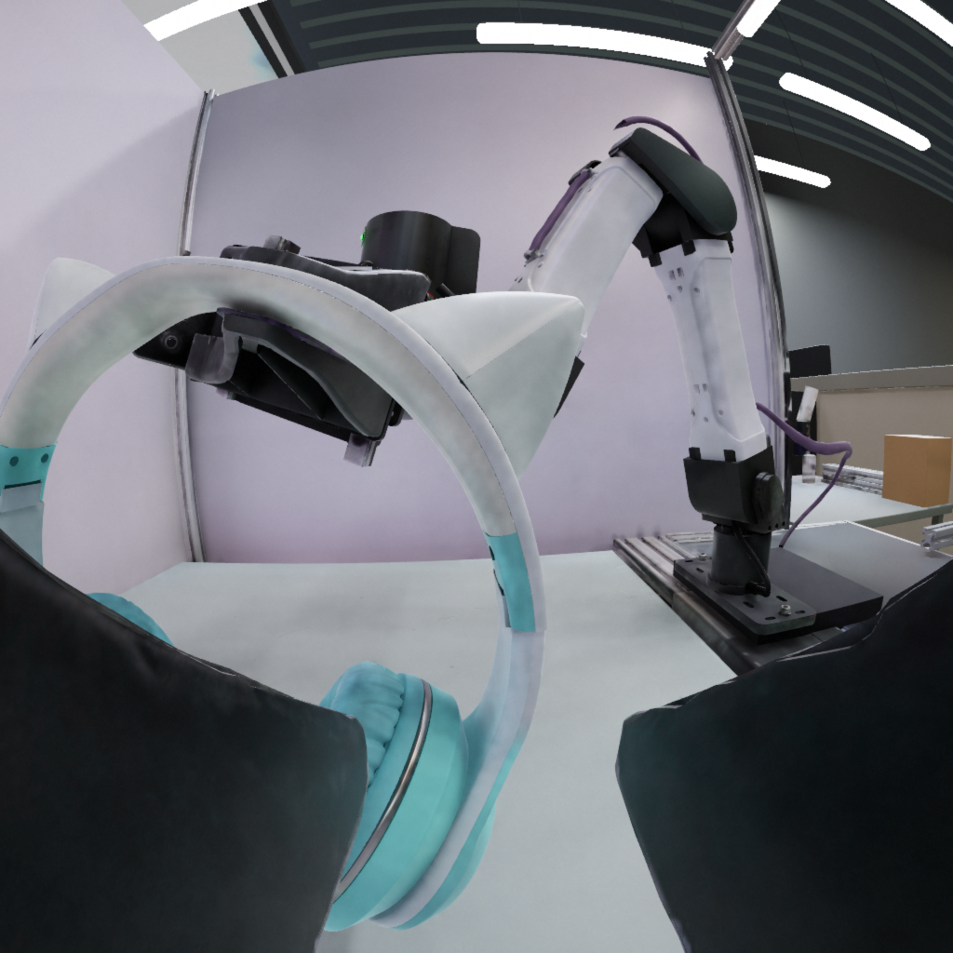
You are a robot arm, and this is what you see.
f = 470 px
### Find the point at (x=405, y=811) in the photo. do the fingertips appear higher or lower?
Higher.

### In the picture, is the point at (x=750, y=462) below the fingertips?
No.

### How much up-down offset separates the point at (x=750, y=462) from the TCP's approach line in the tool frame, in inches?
Up by 0.6 inches.

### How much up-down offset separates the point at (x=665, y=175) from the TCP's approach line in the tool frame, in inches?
Up by 9.6 inches.

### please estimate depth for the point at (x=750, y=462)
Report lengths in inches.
14.4 inches.

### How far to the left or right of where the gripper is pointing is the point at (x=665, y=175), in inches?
Right by 5.7 inches.

